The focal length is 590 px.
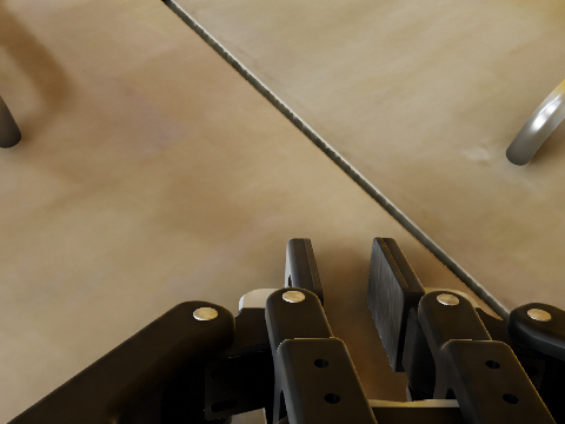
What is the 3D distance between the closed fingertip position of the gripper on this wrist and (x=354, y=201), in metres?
0.029

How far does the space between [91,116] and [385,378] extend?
0.129 m

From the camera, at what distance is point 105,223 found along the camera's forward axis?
0.596ft

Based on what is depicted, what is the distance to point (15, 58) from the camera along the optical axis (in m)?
0.211

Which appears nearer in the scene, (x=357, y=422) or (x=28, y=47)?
(x=357, y=422)

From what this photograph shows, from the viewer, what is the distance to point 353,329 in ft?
0.558

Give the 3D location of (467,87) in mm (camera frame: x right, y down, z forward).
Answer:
(71, -47, 221)

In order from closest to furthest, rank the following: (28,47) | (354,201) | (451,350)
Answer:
(451,350), (354,201), (28,47)

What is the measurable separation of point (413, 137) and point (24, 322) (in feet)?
0.452

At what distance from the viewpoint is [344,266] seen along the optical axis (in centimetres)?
18.0

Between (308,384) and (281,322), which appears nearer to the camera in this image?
(308,384)

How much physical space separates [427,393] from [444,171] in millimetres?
93

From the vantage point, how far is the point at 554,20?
0.244m

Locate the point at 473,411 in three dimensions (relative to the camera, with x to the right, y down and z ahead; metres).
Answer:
(0.029, 0.030, 0.088)

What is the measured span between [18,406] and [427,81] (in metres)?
0.172

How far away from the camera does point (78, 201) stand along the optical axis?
185 millimetres

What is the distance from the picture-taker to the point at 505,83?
0.733 feet

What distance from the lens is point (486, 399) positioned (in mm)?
89

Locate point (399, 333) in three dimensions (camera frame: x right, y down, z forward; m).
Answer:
(0.028, 0.029, 0.138)

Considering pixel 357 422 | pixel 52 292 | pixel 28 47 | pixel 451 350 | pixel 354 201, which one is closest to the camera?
pixel 357 422

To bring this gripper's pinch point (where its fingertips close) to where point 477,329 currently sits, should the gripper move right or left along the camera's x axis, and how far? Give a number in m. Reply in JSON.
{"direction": "right", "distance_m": 0.022}

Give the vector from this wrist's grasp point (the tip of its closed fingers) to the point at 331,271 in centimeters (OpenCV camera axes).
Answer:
(-0.2, 0.2, 0.7)

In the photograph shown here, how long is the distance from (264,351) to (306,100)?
4.58 inches

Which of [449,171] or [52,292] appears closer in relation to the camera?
[52,292]

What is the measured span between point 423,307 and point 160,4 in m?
0.166

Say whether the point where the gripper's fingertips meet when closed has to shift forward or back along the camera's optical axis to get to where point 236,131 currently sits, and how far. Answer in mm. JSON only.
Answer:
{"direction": "forward", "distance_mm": 31}

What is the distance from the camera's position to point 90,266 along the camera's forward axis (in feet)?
0.572
